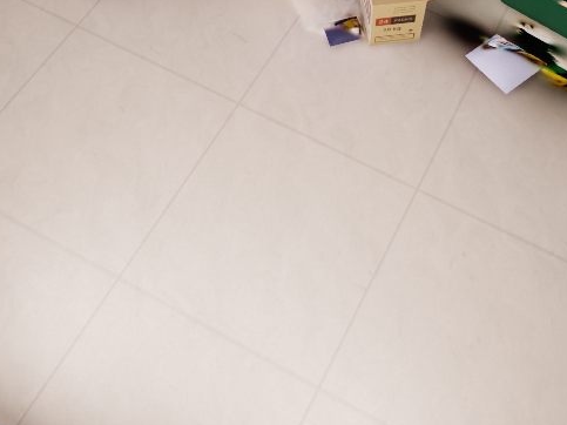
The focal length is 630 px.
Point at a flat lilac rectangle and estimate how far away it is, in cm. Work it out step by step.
Pixel: (498, 58)
Edge pixels: (486, 41), (527, 79)
Size in the image = √((527 - 486)² + (79 - 41)²) = 56 px
Physical size ≈ 18.2 cm
Distance = focal length · physical size / size in the image = 630 · 18.2 / 56 = 204.8 cm
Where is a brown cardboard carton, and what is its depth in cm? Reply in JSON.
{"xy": [384, 29], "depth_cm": 200.0}
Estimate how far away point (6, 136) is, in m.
1.860
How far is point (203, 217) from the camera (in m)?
1.781
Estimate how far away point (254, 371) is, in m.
1.607
